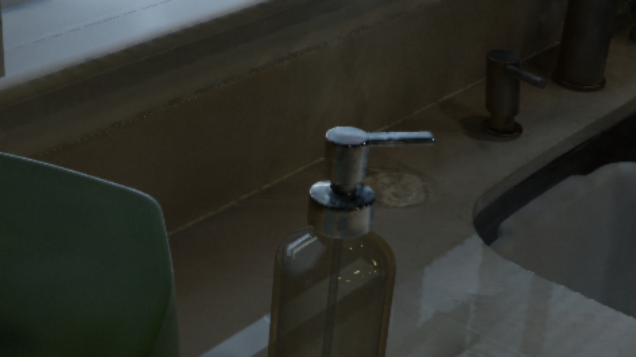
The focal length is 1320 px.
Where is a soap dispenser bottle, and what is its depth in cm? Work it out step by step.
Pixel: (338, 303)
Opposite edges: (269, 333), (386, 346)
Span in the image = sqrt((386 - 269)**2 + (346 - 333)**2) = 118 px
True span ~ 6.7 cm
Distance = focal length * true span / span in the image = 1320 * 6.7 / 118 = 74.9 cm
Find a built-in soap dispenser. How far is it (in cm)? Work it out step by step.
Pixel: (497, 90)
Opposite edges: (516, 52), (516, 114)
Span in the image = 114 - 52 = 62 px
True span ~ 5.4 cm
Distance = focal length * true span / span in the image = 1320 * 5.4 / 62 = 115.0 cm
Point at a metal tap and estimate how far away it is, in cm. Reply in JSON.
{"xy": [580, 33], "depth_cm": 125.7}
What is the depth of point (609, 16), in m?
1.253
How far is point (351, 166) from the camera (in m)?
0.697
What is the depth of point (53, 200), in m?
0.545
